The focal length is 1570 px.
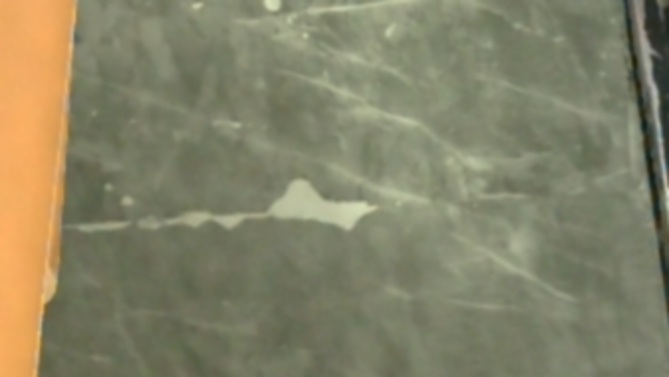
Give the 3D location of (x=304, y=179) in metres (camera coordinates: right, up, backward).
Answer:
(-0.011, 0.003, -0.594)

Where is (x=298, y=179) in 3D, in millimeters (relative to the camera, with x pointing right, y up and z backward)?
(-13, 3, -594)

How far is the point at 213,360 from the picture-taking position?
22.60 inches

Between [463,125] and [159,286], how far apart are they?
0.431 feet

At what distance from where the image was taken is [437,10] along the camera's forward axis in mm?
617

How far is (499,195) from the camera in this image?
0.603m

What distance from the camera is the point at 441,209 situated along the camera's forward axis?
59.9cm

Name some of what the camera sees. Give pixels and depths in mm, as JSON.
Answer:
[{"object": "peach hanger", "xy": [18, 34], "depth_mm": 125}]

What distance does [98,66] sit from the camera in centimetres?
59.4

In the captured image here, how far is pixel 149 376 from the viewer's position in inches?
22.43

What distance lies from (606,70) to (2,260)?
530 mm

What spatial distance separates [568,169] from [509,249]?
39 mm

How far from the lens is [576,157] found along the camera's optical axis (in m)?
0.611

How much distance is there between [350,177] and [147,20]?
0.322 ft

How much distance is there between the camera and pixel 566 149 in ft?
2.004
